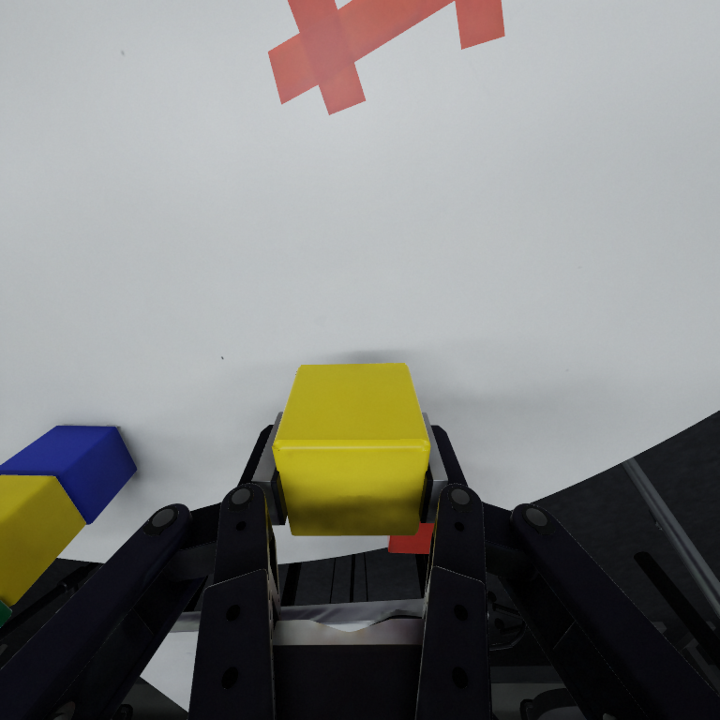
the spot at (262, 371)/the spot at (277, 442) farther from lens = spot at (262, 371)
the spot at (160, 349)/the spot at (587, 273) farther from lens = spot at (160, 349)
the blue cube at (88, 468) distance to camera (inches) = 8.0
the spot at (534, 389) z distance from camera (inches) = 8.1
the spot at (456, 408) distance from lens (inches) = 8.5
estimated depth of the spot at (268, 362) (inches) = 7.9
